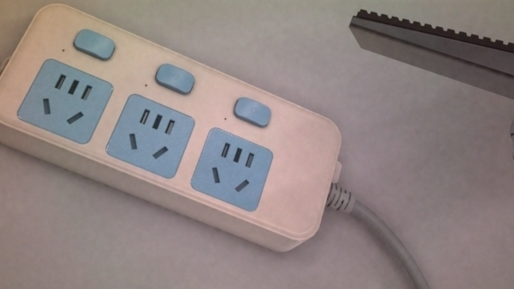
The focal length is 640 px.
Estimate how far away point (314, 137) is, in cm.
32.5
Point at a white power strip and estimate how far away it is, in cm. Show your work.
Pixel: (75, 77)
Endpoints: (3, 61), (355, 202)
Apparent span = sqrt((355 - 3)^2 + (202 - 61)^2) = 379 px
Real span ≈ 18.2 cm
Depth = focal length * real span / apparent span = 640 * 18.2 / 379 = 30.7 cm
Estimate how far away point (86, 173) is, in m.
0.307
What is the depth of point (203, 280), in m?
0.312
